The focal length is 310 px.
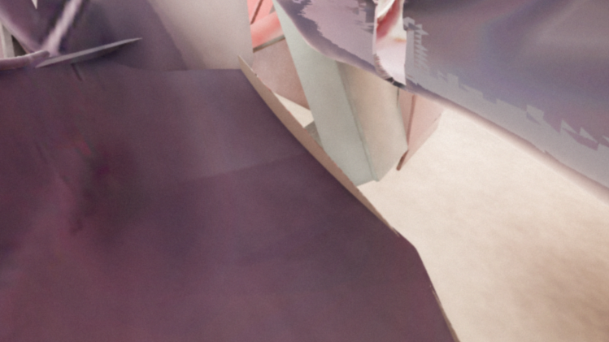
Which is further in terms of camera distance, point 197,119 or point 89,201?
point 197,119

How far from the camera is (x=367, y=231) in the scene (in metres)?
0.22

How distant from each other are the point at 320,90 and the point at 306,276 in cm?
12.9

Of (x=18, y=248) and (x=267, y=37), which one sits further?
(x=267, y=37)

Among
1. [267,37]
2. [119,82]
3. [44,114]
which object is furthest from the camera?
[267,37]

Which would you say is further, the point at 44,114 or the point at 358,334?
the point at 358,334

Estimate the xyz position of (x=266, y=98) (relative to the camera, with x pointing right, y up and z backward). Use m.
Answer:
(-0.032, 0.058, -0.241)

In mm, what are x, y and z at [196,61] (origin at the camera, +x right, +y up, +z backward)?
(-75, 75, -201)

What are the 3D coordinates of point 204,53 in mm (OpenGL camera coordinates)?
(-72, 84, -208)

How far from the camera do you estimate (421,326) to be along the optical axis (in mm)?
198

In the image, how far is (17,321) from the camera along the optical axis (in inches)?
2.81

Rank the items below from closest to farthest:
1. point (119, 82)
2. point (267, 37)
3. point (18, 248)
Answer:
point (18, 248)
point (119, 82)
point (267, 37)

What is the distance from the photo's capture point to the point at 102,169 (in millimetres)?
118

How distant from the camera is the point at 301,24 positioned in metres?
0.17

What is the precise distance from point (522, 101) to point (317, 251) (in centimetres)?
12.5

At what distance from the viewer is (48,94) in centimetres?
10.9

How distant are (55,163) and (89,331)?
5.7cm

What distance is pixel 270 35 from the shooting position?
0.994 ft

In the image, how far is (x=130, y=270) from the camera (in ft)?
0.36

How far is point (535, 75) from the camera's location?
95mm

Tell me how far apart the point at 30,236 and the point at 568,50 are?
15.4 centimetres

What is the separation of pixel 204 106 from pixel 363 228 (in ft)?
0.44

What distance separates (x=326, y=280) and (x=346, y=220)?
0.05m
